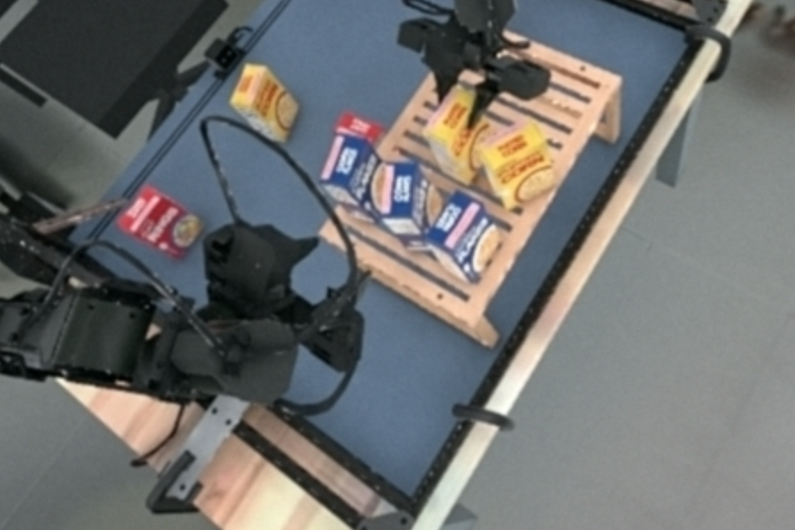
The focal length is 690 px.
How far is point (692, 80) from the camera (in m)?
1.120
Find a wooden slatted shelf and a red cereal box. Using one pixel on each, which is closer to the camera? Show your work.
Wooden slatted shelf: pixel (591, 79), depth ≈ 96.1 cm
Red cereal box: pixel (159, 212), depth ≈ 108.8 cm
Compare the depths: 96.1 < 108.8
Closer to the camera: wooden slatted shelf
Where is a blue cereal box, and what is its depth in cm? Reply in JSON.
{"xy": [466, 228], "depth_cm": 77.4}
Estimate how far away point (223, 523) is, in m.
0.987
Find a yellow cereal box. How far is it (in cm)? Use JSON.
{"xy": [452, 160], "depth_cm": 86.5}
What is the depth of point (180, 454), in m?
1.010
